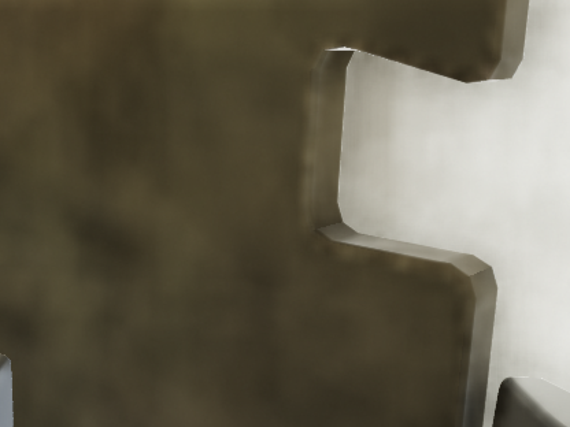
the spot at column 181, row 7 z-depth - 11.9 centimeters.
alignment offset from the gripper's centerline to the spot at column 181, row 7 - Left: 0.8 centimeters; up: 4.0 centimeters.
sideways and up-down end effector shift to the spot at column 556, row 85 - Right: 3.8 centimeters; up: 3.1 centimeters.
